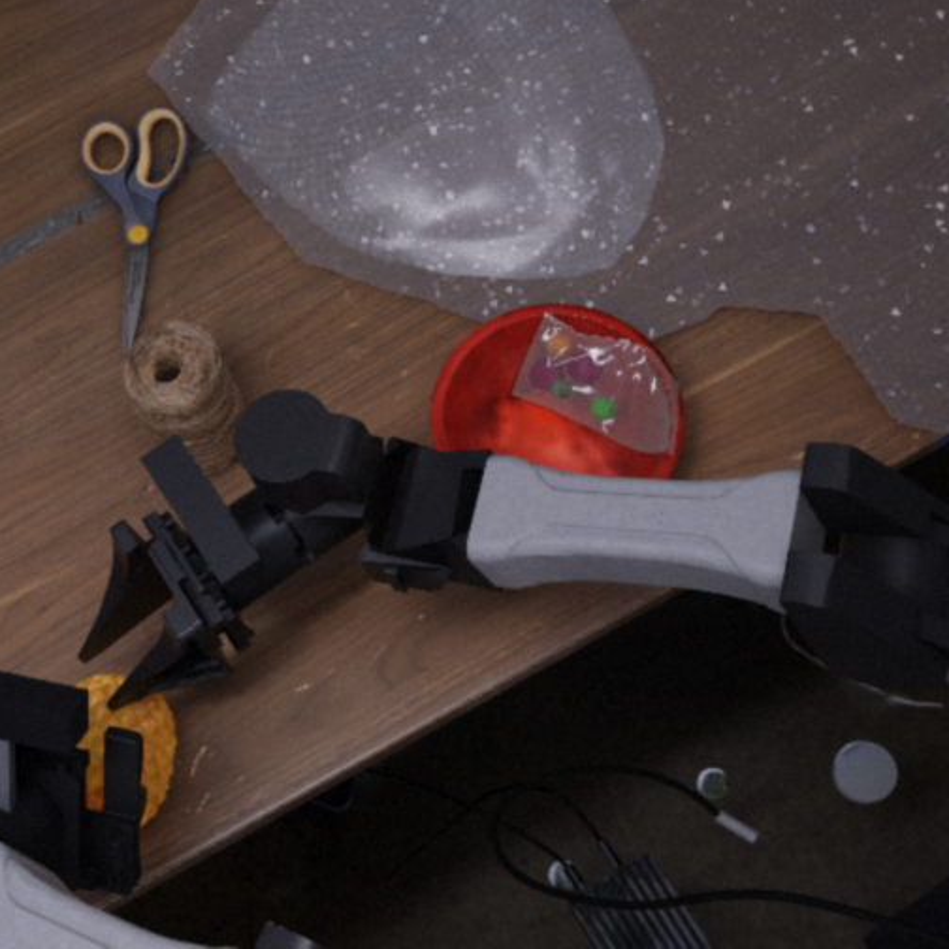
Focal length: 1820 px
the clear bubble wrap at (409, 31) camera depth (m):
1.32
the clear plastic packet at (569, 364) width, estimated (m):
0.06
measured depth of the clear plastic packet at (569, 364) (m):
1.22
length (the clear plastic packet at (569, 364)) (m):
0.11
